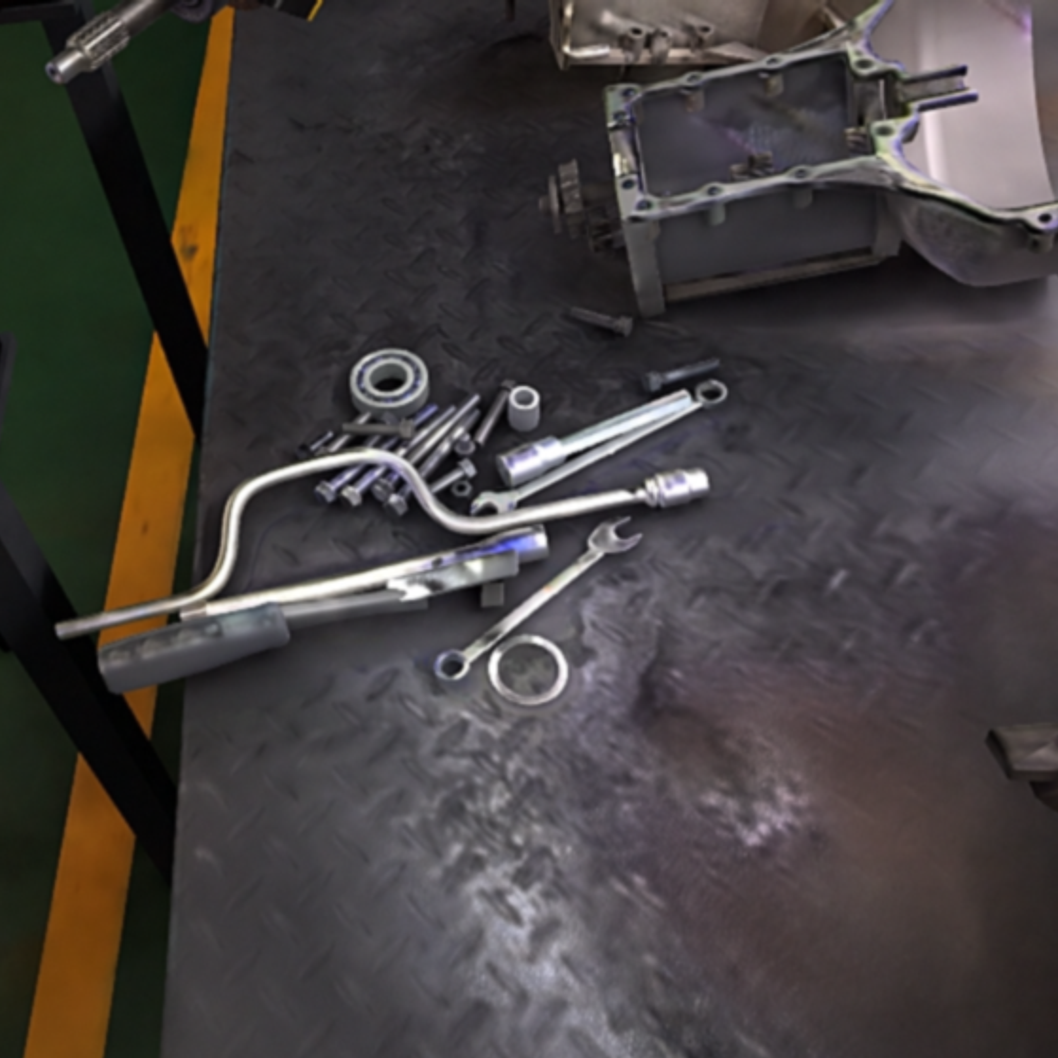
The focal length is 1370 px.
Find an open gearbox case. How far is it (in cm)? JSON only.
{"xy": [877, 108], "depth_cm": 87.7}
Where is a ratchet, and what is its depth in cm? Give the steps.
Pixel: (127, 661)
Edge pixels: (100, 666), (518, 569)
Apparent size = sqrt((518 - 100)^2 + (666 - 569)^2) = 429 px
True size ≈ 24.3 cm
Distance = focal length * true size / apparent size = 1370 * 24.3 / 429 = 77.6 cm
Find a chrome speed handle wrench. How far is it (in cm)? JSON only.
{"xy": [680, 491], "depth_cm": 82.4}
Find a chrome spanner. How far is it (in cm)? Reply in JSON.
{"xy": [606, 540], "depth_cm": 82.1}
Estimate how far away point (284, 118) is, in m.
1.095
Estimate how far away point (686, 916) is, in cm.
69.1
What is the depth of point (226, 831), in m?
0.739
